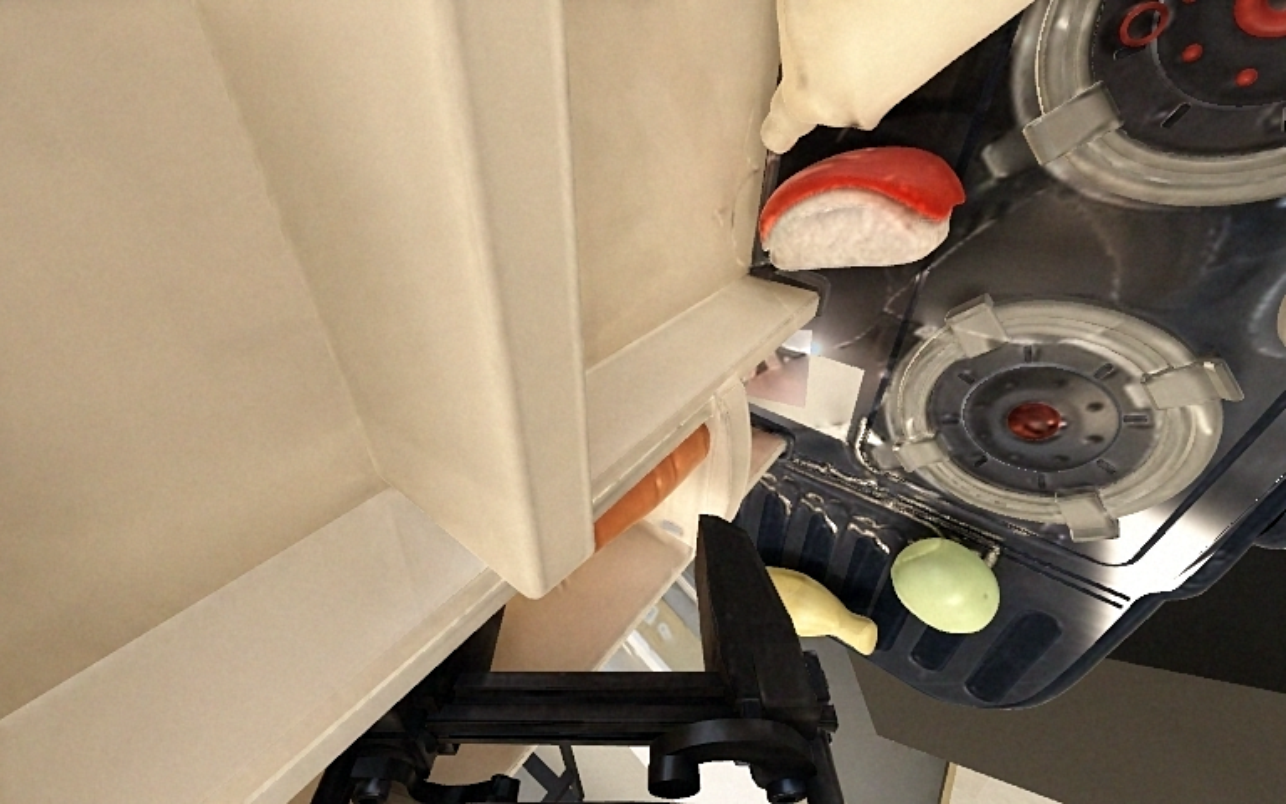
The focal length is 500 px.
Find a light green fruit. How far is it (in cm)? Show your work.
Position in the image: (955, 587)
Edge pixels: (920, 619), (971, 551)
Span in pixels = sqrt((971 - 920)^2 + (619 - 551)^2) = 85 px
Actual span: about 3.3 cm
Distance from the camera = focal length * actual span / span in pixels = 500 * 3.3 / 85 = 19.4 cm
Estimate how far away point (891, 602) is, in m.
0.241
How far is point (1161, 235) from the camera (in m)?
0.130
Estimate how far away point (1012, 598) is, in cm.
20.3
